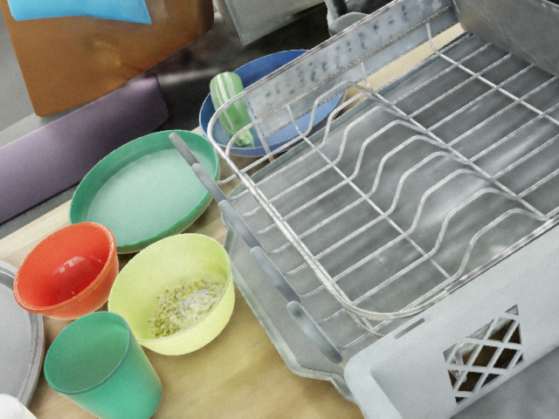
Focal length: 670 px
Taking depth into account, the grey dish rack at pixel (375,49) and the red-orange bowl at pixel (84,283) are 39.2 cm apart.
As the crow flies, the yellow-green bowl at pixel (141,278) to the grains at pixel (162,335) is 6.3 cm.
The distance from the surface at (320,35) to the green cup at pixel (84,374) is 196.0 cm.
The 3D distance between the surface at (211,353) and the surface at (10,325) comes to 24.5 cm.
